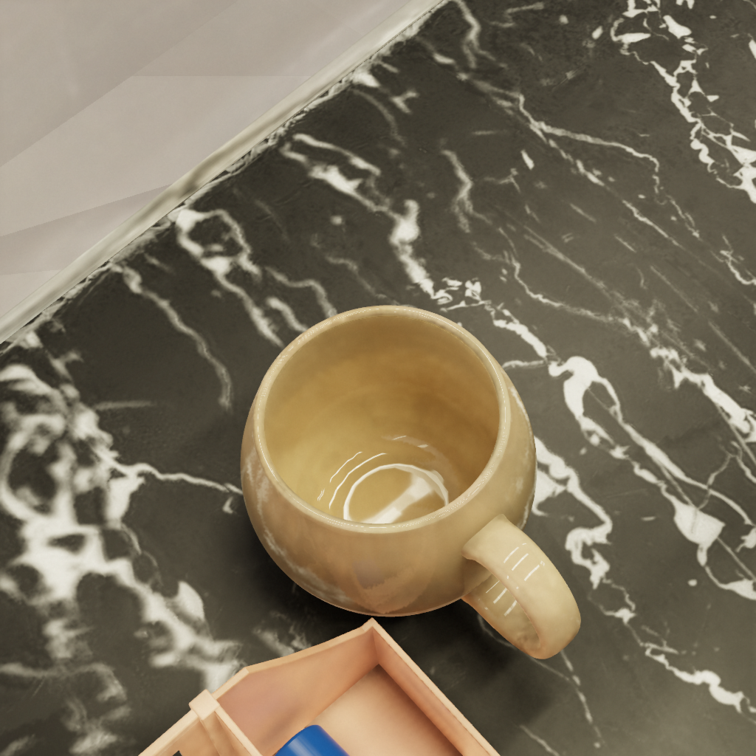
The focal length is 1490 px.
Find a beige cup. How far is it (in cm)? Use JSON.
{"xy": [362, 399], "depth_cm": 56.7}
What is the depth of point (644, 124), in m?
0.648
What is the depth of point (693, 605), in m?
0.544
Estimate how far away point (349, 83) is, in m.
0.669
